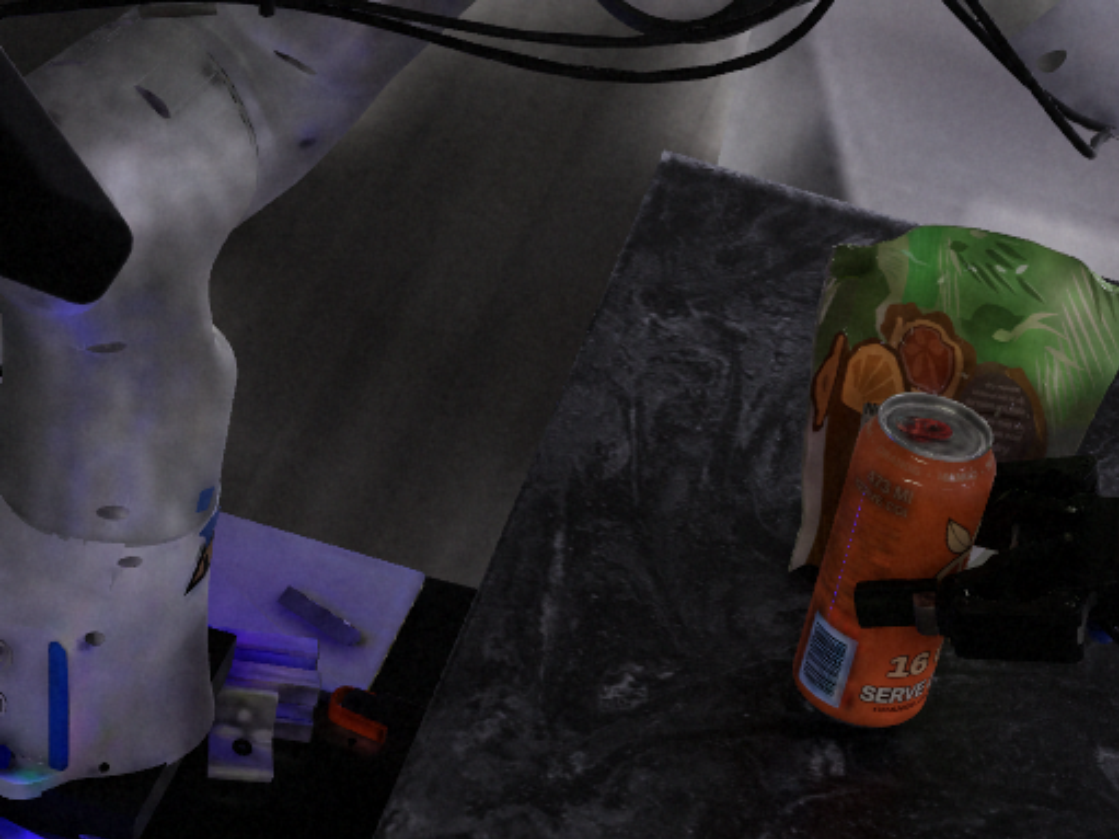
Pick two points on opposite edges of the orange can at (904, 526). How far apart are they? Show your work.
Actual size: about 16.3 cm
Endpoints: (845, 724), (944, 396)
Apparent size = sqrt((944 - 845)^2 + (724 - 396)^2) = 343 px
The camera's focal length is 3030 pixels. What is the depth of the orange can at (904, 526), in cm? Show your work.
Depth = focal length * actual size / apparent size = 3030 * 16.3 / 343 = 144.0 cm
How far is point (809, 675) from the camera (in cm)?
144.2
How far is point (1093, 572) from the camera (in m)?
1.381
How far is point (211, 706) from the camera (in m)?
1.600
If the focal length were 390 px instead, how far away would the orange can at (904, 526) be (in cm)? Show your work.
Depth = focal length * actual size / apparent size = 390 * 16.3 / 343 = 18.5 cm
